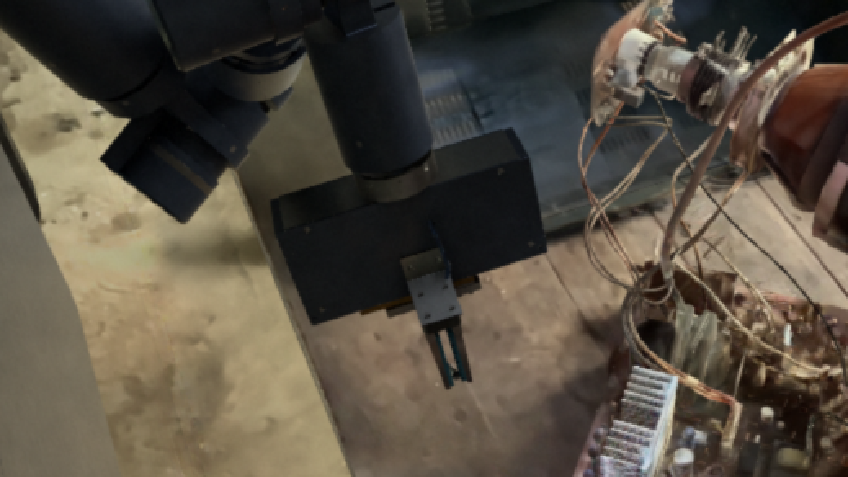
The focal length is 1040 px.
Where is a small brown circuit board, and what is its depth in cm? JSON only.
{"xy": [618, 67], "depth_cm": 65.3}
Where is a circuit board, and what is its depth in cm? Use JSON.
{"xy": [729, 381], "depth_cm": 78.6}
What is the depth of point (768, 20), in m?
1.004
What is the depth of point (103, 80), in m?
0.678
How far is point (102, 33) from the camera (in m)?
0.651
